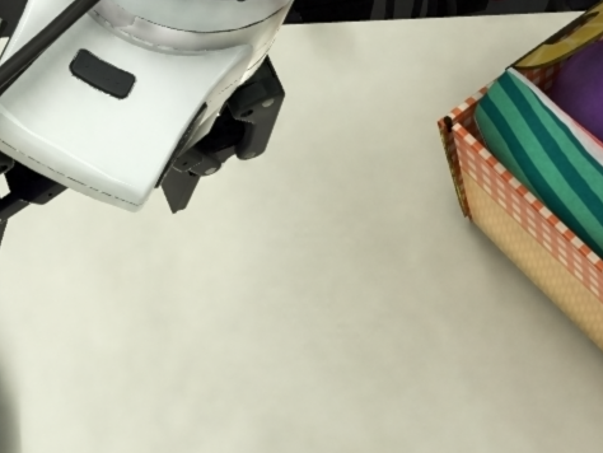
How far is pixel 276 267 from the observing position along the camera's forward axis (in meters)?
0.812

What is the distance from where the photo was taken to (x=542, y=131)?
0.733 metres

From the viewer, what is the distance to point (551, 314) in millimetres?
817

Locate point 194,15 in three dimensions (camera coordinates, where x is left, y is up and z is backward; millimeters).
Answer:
(34, 66, -459)

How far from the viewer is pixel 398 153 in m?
0.858

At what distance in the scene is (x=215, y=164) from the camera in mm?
642

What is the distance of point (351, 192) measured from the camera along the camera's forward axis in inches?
33.12

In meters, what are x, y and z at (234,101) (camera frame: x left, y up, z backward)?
(0.027, 0.052, -0.604)

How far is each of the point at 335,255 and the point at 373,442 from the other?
0.109 m

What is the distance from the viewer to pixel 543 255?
0.778 meters

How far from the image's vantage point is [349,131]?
861 mm

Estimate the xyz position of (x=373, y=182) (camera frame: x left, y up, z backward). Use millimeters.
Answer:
(-41, 25, -846)

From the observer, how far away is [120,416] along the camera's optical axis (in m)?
0.760

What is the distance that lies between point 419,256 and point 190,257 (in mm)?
127
